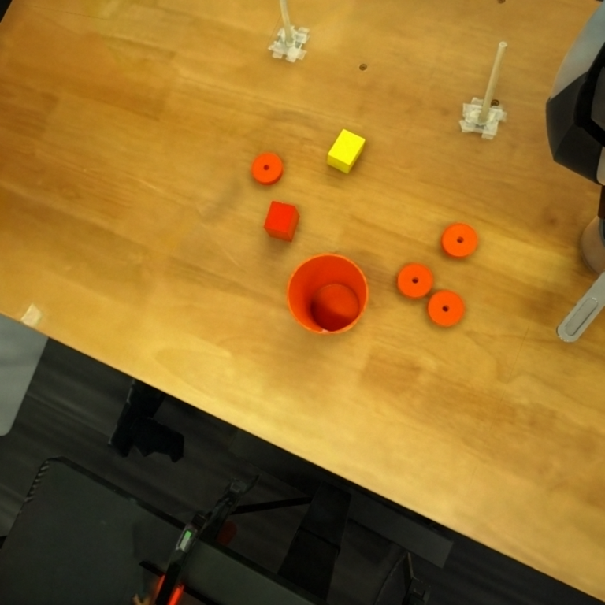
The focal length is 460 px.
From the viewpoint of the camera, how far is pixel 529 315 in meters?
0.479

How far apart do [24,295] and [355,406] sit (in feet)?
1.420

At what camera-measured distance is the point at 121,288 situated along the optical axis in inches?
22.08

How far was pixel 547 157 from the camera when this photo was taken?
504 millimetres

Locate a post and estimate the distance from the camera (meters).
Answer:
(483, 120), 0.515 meters

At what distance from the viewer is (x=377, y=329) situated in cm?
50.2

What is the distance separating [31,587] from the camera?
1.578 feet

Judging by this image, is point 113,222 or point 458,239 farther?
point 113,222

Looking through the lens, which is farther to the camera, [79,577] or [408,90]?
[408,90]

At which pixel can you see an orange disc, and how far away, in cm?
(439, 315), 48.4 cm

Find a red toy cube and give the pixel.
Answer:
(279,212)

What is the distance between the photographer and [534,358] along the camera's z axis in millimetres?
471

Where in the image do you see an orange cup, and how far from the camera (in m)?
(331, 289), 0.515 m

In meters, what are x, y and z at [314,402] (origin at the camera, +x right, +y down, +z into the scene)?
(0.013, 0.109, 0.500)

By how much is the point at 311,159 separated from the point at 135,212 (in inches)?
9.00

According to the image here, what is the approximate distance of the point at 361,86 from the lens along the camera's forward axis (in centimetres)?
55.5

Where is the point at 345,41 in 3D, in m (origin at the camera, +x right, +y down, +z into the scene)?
(0.053, -0.322, 0.569)

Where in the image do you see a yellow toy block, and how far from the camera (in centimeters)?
[338,157], 51.4 centimeters

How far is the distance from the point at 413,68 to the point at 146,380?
484 mm

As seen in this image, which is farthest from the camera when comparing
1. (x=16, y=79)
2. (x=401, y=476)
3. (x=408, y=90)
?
(x=16, y=79)

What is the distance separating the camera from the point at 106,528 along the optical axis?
479 mm

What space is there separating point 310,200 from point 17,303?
15.33 inches
